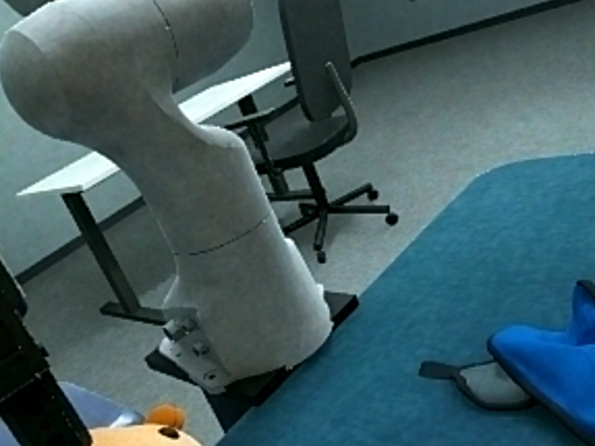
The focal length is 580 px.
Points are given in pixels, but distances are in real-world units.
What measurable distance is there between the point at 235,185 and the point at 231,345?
15.8cm

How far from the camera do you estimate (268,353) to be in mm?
568

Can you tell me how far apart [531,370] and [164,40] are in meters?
0.38

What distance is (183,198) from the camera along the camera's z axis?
0.52 metres

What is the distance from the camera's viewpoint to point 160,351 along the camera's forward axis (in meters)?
0.68

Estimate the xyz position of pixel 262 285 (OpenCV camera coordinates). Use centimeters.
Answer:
(-3.8, 6.0, 55.7)

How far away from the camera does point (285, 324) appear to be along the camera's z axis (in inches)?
22.46

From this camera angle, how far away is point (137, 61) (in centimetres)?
46.1

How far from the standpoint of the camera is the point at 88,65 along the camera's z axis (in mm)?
434

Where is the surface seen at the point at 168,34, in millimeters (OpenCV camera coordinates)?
(-111, -157, 481)

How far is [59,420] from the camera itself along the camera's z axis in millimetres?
197

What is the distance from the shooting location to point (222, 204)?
0.53 metres

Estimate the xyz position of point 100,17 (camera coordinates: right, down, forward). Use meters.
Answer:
(-0.157, -0.160, 0.445)

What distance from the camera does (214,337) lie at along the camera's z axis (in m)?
0.56
